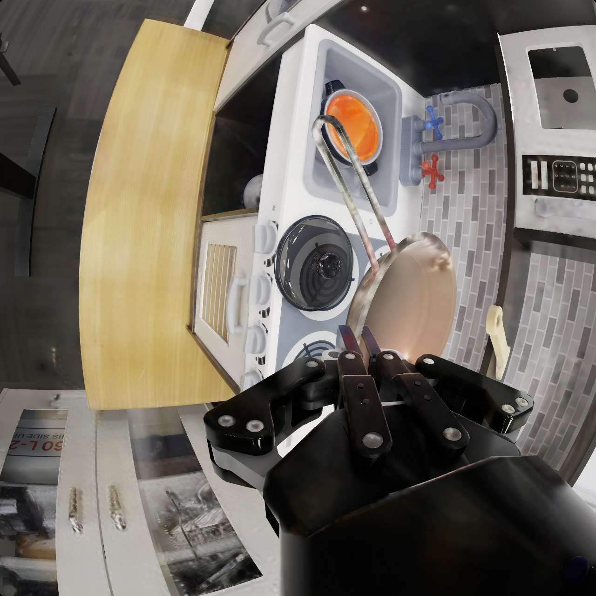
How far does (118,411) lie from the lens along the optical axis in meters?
0.854

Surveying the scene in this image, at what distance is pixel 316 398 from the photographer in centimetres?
12.2

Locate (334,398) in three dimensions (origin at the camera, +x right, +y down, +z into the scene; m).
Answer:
(0.016, 0.045, 0.123)

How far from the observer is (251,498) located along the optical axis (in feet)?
2.027

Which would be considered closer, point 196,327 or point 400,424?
point 400,424

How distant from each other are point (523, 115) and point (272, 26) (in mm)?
393

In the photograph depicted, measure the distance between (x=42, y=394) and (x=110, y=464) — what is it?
1.686 ft

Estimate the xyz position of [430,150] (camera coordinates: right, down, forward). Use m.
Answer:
(0.210, -0.233, 0.383)

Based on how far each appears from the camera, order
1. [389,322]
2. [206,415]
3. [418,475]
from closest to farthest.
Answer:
1. [418,475]
2. [206,415]
3. [389,322]

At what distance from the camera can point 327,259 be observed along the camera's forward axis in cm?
33.3

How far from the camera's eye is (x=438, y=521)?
0.100ft

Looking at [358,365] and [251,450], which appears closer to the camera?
[251,450]

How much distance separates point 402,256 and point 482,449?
0.514 ft

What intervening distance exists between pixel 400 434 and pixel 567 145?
1.111ft

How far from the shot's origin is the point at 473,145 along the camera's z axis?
32.0 cm

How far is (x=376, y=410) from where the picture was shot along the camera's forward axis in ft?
0.272

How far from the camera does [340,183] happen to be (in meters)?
0.126

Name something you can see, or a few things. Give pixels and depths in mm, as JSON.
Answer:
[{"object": "hob knob", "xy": [264, 235], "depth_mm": 375}, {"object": "brown pan", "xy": [405, 298], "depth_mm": 217}, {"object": "faucet", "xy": [481, 142], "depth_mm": 308}, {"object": "dark pot lid", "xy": [303, 245], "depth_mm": 329}]
